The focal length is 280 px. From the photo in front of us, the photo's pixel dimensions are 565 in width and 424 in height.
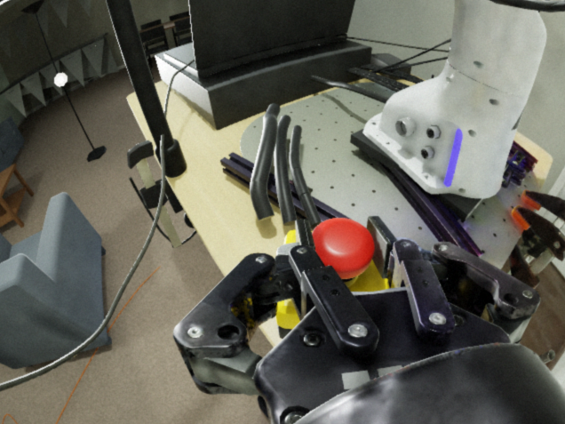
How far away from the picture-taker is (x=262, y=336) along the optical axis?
1.280 meters

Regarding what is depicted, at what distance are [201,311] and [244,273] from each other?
1.07 inches

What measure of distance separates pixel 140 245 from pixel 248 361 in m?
1.876

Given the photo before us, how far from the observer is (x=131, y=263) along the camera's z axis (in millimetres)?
1609

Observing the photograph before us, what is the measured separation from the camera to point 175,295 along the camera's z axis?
1.452 m

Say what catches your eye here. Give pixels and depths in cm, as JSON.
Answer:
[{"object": "black clamp", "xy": [539, 225], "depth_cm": 28.1}]

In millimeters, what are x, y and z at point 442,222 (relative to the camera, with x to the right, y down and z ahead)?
(186, 12, 293)

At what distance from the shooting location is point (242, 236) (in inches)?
13.30

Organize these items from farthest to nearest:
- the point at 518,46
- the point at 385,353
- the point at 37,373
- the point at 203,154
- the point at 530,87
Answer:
the point at 203,154
the point at 530,87
the point at 518,46
the point at 37,373
the point at 385,353

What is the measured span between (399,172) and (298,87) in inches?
12.10

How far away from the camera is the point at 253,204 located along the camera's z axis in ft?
1.051

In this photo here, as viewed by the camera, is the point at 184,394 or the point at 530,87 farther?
the point at 184,394

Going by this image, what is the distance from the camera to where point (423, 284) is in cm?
9.0

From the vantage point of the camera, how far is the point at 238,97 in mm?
482

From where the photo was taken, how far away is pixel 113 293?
146.6 cm

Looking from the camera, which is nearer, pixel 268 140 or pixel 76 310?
pixel 268 140

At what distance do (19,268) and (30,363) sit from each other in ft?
2.833

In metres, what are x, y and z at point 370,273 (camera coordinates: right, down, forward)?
(0.057, 0.040, 0.175)
